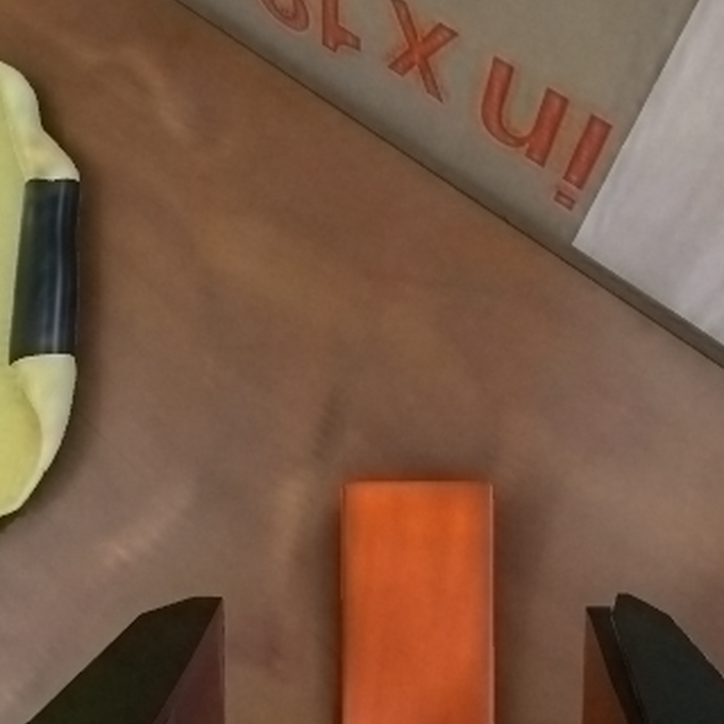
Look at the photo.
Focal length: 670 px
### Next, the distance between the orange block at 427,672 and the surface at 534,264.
My estimate is 9.7 centimeters.

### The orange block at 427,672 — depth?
I'd estimate 13.6 centimeters.

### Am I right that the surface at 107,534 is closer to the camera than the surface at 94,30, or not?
Yes.

